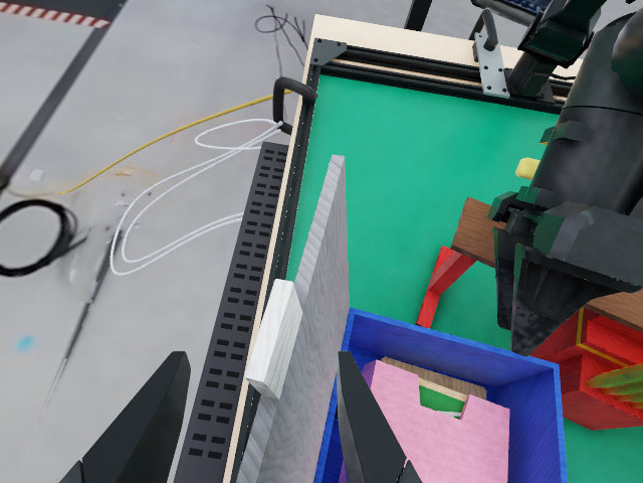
What distance is the spot at column 280, row 482 from the camera at?
[A] 1 inch
[B] 2 inches
[C] 6 inches
[D] 3 inches

C

How far back from the lens is the spot at column 460, row 192?
[A] 10 inches
[B] 23 inches
[C] 15 inches
[D] 35 inches

B

How much farther from the viewer is the spot at column 496, row 176 than the spot at column 605, row 390?
[A] 9 inches
[B] 15 inches
[C] 24 inches
[D] 6 inches

A

